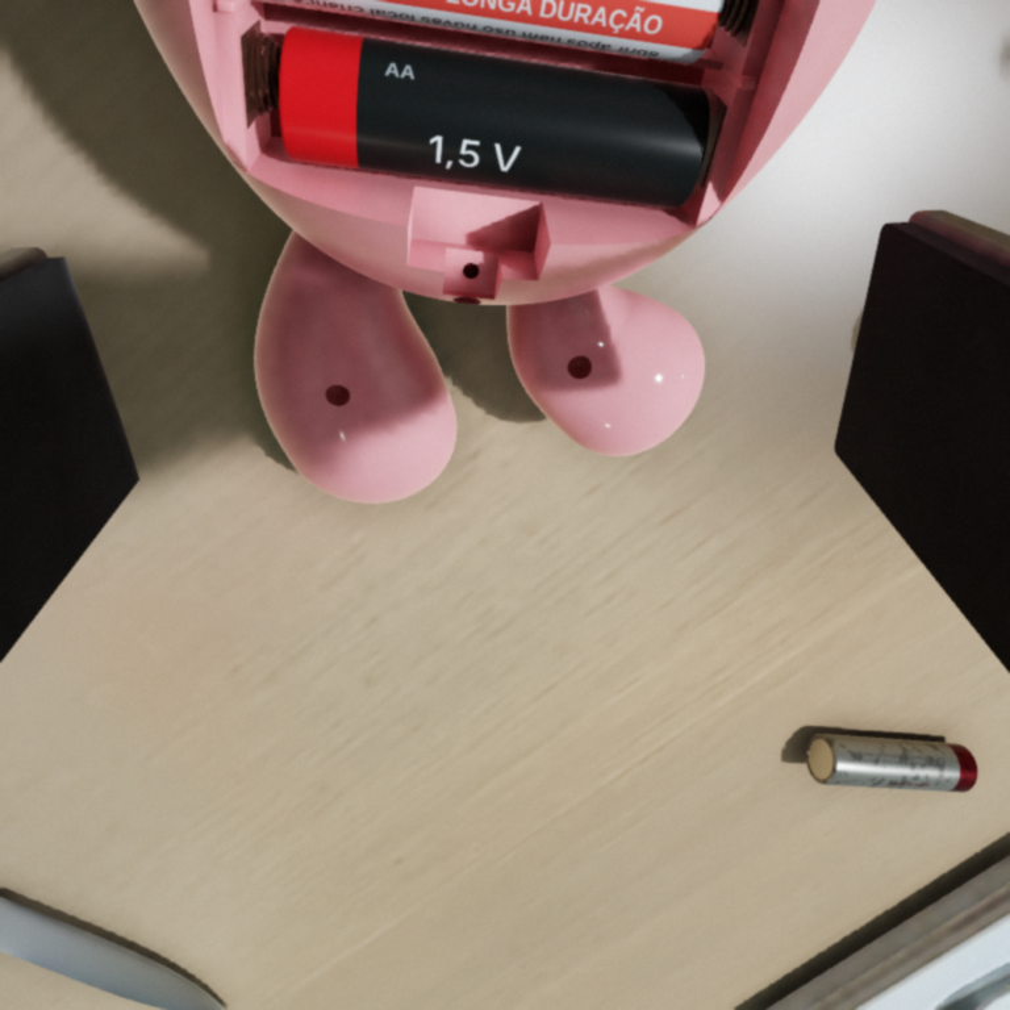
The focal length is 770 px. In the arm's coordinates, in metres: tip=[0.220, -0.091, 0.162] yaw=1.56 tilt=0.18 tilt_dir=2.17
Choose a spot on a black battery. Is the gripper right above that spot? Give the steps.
Black battery: pixel (384, 104)
Spot straight below the gripper: (435, 265)
Gap right in the picture ≈ -0.008 m
Gap up in the picture ≈ 0.028 m
Picture right, in the arm's axes = (cos(yaw), sin(yaw)) = (cos(1.56), sin(1.56)) = (0.011, 1.000)
Picture up, in the arm's axes = (-sin(yaw), cos(yaw)) = (-1.000, 0.011)
Move = gap right × picture right + gap up × picture up = -0.008 × (0.011, 1.000) + 0.028 × (-1.000, 0.011) = (-0.028, -0.008) m
Goal = tip + move = (0.220, -0.091) + (-0.028, -0.008) = (0.192, -0.099) m
Distance to move = √((-0.028)² + (-0.008)²) = 0.029 m
Lined up (within 0.02 m)? 0.029 ≥ 0.02, so no
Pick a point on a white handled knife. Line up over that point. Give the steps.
White handled knife: pixel (19, 929)
Spot straight below the gripper: (435, 265)
Gap right in the picture ≈ -0.125 m
Gap up in the picture ≈ -0.162 m
Picture right, in the arm's axes = (cos(yaw), sin(yaw)) = (cos(1.56), sin(1.56)) = (0.011, 1.000)
Picture up, in the arm's axes = (-sin(yaw), cos(yaw)) = (-1.000, 0.011)
Move = gap right × picture right + gap up × picture up = -0.125 × (0.011, 1.000) + (-0.162) × (-1.000, 0.011) = (0.161, -0.127) m
Goal = tip + move = (0.220, -0.091) + (0.161, -0.127) = (0.381, -0.218) m
Distance to move = √(0.161² + (-0.127)²) = 0.205 m
Lined up already (within 0.02 m)? 0.205 ≥ 0.02, so no
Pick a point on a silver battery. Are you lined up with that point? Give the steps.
Silver battery: pixel (901, 756)
Spot straight below the gripper: (435, 265)
Gap right in the picture ≈ 0.122 m
Gap up in the picture ≈ -0.144 m
Picture right, in the arm's axes = (cos(yaw), sin(yaw)) = (cos(1.56), sin(1.56)) = (0.011, 1.000)
Picture up, in the arm's axes = (-sin(yaw), cos(yaw)) = (-1.000, 0.011)
Move = gap right × picture right + gap up × picture up = 0.122 × (0.011, 1.000) + (-0.144) × (-1.000, 0.011) = (0.145, 0.120) m
Goal = tip + move = (0.220, -0.091) + (0.145, 0.120) = (0.365, 0.029) m
Distance to move = √(0.145² + 0.120²) = 0.188 m
Lined up (within 0.02 m)? 0.188 ≥ 0.02, so no
